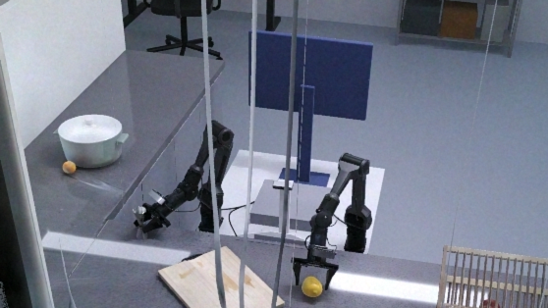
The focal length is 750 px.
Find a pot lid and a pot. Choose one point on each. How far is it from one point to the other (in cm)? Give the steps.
Pot lid: at (98, 124), depth ≈ 315.5 cm
Pot: at (89, 150), depth ≈ 307.9 cm
Gap across the image ≈ 12.1 cm
Depth gap = 315.5 - 307.9 = 7.6 cm
Straight-line distance = √(gap across the image² + depth gap²) = √(12.1² + 7.6²) = 14.3 cm
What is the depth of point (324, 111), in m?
3.124
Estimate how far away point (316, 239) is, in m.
2.531
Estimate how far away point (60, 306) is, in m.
2.437
